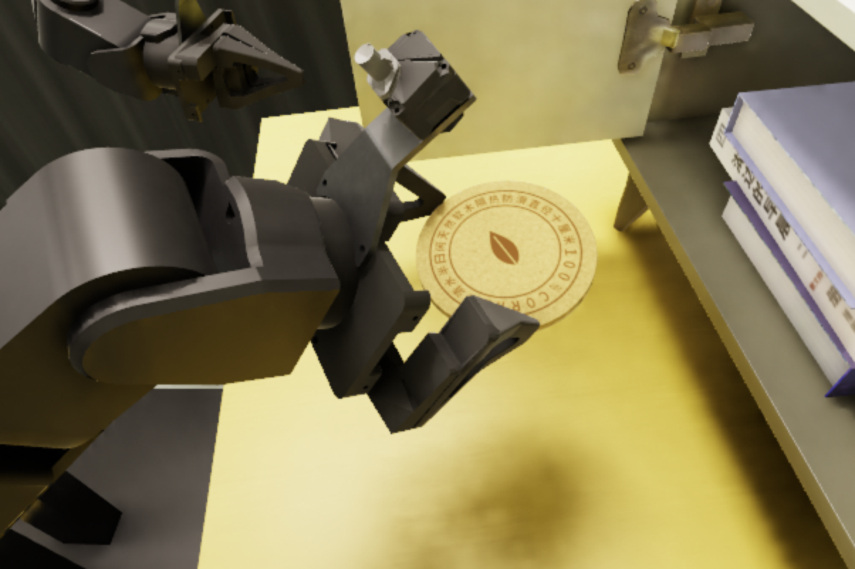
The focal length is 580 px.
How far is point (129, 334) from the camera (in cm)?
17.0
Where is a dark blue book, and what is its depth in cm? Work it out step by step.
Pixel: (825, 348)
Opposite edges: (725, 181), (849, 394)
Span in pixels = √((849 − 725)² + (394 − 181)²) = 246 px
Physical span ≈ 16.6 cm
Distance = focal length × physical span / span in pixels = 580 × 16.6 / 246 = 39.1 cm
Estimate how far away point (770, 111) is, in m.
0.386
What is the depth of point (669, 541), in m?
0.425
